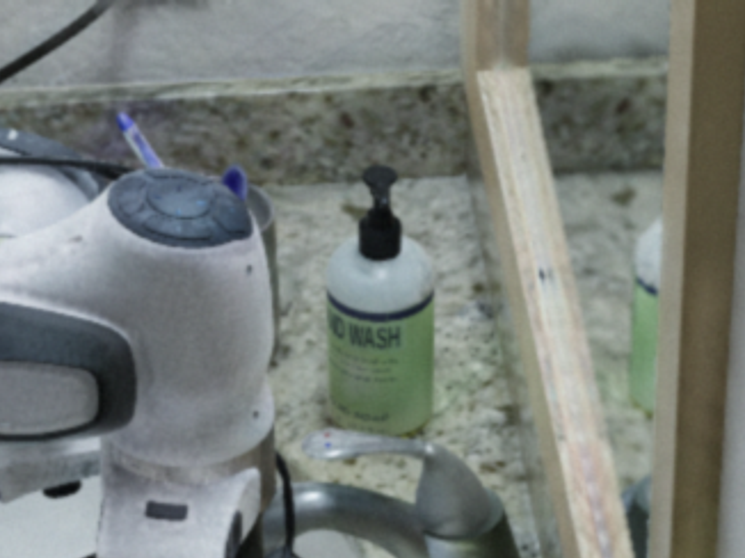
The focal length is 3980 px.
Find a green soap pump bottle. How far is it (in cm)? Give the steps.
Pixel: (391, 387)
Endpoints: (327, 337), (433, 337)
Size in the image = 433 − 327 = 106 px
Physical size ≈ 6.6 cm
Depth = focal length × physical size / size in the image = 3980 × 6.6 / 106 = 247.8 cm
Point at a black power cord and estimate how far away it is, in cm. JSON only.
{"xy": [7, 69], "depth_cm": 256.5}
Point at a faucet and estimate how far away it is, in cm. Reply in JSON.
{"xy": [446, 490], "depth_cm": 234.6}
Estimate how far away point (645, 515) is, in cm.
205.5
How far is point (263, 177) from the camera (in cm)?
273.6
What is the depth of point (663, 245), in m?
1.815
